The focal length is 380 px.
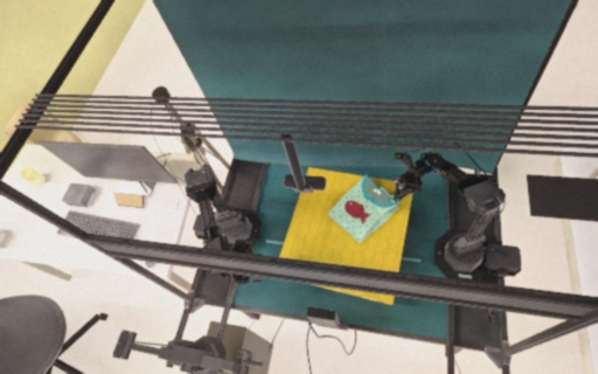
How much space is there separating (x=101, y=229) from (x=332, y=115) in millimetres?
1618

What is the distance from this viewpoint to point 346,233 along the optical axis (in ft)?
5.06

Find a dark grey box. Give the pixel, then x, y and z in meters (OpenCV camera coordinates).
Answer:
(78, 199), at (-1.114, 0.062, 1.945)

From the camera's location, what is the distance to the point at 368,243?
150.3cm

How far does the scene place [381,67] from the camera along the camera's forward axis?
4.357 ft

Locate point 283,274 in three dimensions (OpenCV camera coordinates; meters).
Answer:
(-0.039, 0.216, 0.956)

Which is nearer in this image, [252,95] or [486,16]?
[486,16]

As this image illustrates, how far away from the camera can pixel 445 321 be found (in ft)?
4.60

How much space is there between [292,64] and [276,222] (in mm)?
698

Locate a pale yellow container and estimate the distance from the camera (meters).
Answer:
[39,179], 2.095 meters

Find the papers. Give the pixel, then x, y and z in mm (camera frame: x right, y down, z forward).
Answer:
[127,185], at (-889, -9, 1997)

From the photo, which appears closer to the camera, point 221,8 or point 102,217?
point 221,8

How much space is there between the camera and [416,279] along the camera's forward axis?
0.80m

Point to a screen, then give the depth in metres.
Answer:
[101,163], 1.807 metres

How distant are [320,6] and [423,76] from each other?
440 mm

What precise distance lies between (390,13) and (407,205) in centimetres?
73.7

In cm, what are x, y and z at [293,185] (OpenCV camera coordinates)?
(-1.1, -0.4, 81.9)

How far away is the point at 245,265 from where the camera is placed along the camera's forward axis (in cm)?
95.5

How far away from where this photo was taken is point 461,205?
5.308ft

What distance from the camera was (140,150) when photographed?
63.75 inches

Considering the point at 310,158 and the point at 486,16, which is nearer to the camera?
the point at 486,16
